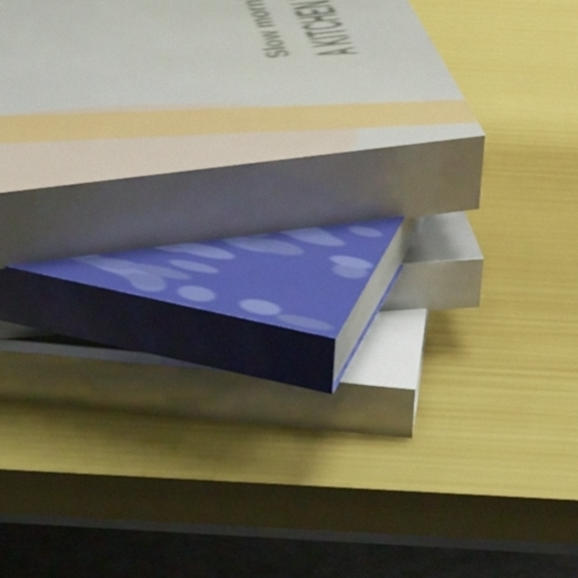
Do you think the spot at pixel (x=496, y=134) or the light grey book at (x=0, y=168) is closer to the camera? Reply in plain English. Answer: The light grey book at (x=0, y=168) is the nearer one.
Do you think the blue book at (x=311, y=311) or the spot at pixel (x=408, y=574) is closer to the camera? Reply in plain English. Answer: The blue book at (x=311, y=311) is the nearer one.
Depth of the spot at pixel (x=337, y=416) from the viewer? Report lengths in cm. Reply in plain English. Answer: The depth is 119.2 centimeters.
how far away is the spot at pixel (x=128, y=376) from the camera in this shot
Report lengths in cm. Reply in plain English. Answer: About 119.2 centimeters.
What is the distance between the camera and the spot at pixel (x=321, y=110)? Report lengths in cm. Reply in plain English. Answer: Depth: 119.5 centimeters.
Where along the depth axis is the spot at pixel (x=119, y=232), counting from the camera? Report lengths in cm. Reply in plain English. Answer: 116.4 centimeters or so.
Compute the depth of the spot at pixel (x=351, y=215) in camera coordinates. Report lengths in cm. Reply in plain English. Answer: Estimated at 118.9 centimeters.
